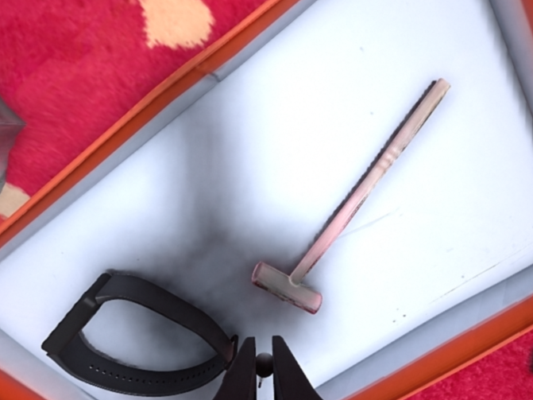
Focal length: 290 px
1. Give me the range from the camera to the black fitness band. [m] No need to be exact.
0.15 metres
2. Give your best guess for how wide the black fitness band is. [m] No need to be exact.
0.08 metres
